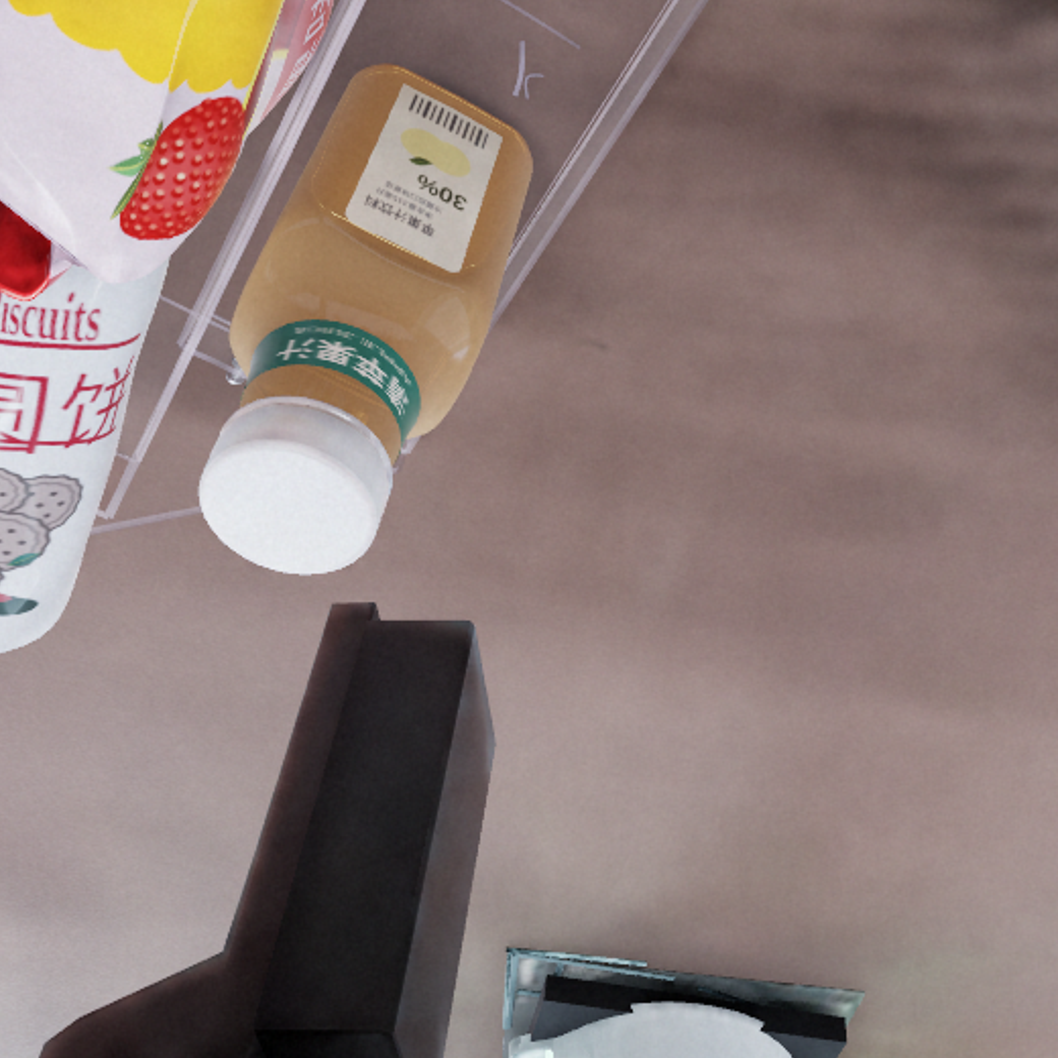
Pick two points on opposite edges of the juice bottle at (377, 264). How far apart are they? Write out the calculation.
Real span ≈ 5.6 cm
Endpoints: (280, 215), (489, 320)
Apparent span = √((489 - 280)² + (320 - 215)²) = 234 px
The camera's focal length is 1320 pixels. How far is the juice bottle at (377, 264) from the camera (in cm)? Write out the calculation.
Depth = focal length × real span / apparent span = 1320 × 5.6 / 234 = 31.6 cm
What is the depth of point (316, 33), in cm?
28.2
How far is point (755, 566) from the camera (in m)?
0.529
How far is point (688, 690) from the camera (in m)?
0.578
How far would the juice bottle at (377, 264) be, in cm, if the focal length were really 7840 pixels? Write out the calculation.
Depth = focal length × real span / apparent span = 7840 × 5.6 / 234 = 187.6 cm
